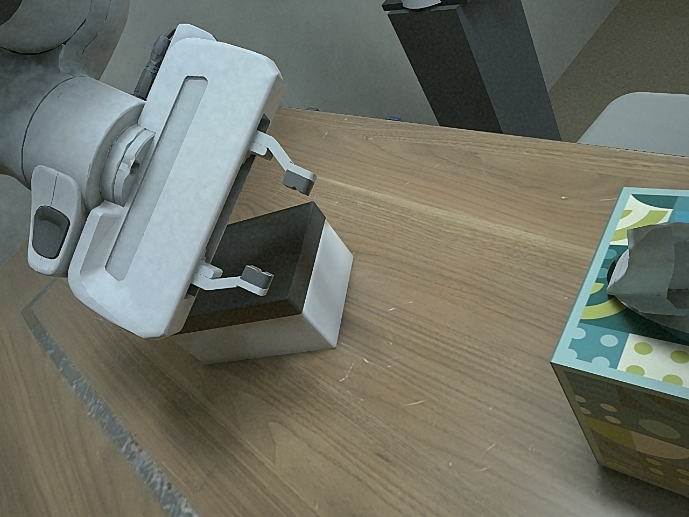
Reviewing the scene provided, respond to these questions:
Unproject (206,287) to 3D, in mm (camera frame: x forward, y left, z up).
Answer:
(365, 91, -19)

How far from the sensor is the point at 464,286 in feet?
1.551

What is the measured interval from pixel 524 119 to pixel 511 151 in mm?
476

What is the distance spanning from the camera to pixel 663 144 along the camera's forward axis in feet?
3.638

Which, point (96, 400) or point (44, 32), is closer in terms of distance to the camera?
point (44, 32)

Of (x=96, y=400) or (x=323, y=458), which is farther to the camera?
(x=96, y=400)

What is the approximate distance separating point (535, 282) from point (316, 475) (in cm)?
22.9

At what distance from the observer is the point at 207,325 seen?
1.636 ft

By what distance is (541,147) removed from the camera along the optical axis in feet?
1.745

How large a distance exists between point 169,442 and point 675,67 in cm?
189.5

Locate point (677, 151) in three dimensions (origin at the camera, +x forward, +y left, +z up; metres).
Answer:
(1.081, -0.652, 0.210)

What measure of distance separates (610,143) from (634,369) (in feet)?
3.544

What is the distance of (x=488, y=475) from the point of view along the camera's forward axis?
366 millimetres

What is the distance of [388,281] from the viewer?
0.519 metres

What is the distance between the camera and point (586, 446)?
0.348 m

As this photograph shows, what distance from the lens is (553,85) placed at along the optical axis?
6.514ft

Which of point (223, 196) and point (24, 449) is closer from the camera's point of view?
point (223, 196)
